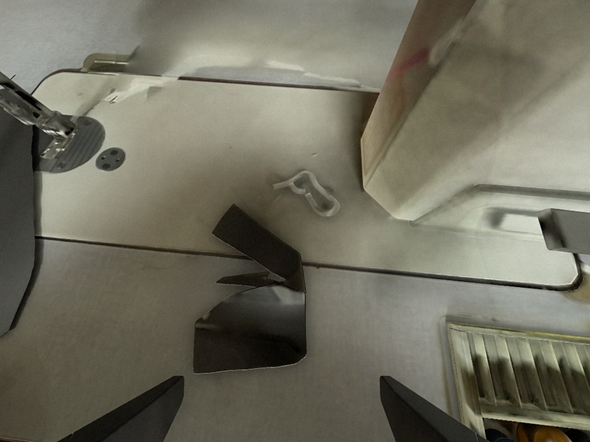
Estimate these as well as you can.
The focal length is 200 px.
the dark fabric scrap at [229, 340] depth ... 12.8 centimeters
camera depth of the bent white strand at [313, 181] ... 16.7 centimeters
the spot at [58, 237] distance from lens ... 15.6 centimeters
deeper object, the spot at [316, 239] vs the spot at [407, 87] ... the spot at [316, 239]
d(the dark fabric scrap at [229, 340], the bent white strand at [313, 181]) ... 13.0 centimeters
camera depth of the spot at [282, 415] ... 11.8 centimeters
